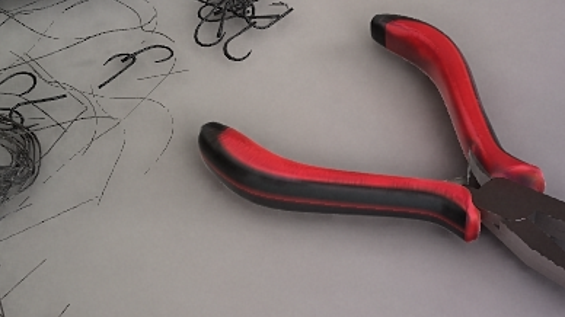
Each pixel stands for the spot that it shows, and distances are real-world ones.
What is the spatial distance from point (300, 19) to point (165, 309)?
12.5 centimetres

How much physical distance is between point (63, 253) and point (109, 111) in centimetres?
5.8

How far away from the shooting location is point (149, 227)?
261mm

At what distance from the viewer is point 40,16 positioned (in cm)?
34.5

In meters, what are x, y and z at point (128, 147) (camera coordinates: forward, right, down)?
(0.287, -0.046, -0.003)

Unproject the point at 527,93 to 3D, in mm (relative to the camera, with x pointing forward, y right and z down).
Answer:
(282, 75, -20)

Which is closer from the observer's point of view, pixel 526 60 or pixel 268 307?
pixel 268 307

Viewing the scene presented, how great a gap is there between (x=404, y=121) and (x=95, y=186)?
0.092 metres

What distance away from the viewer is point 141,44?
32.5 cm

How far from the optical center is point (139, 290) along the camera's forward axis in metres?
0.246

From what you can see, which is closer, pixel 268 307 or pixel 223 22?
pixel 268 307

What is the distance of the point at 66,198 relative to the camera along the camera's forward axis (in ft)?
0.899

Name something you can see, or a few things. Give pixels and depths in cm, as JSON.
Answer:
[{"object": "red handled pliers", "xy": [316, 191], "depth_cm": 24.6}]

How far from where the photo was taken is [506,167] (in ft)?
0.796

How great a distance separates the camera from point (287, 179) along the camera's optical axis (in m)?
0.248

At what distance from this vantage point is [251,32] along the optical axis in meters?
0.322

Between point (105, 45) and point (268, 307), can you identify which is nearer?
point (268, 307)

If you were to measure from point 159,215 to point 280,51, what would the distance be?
0.256 ft
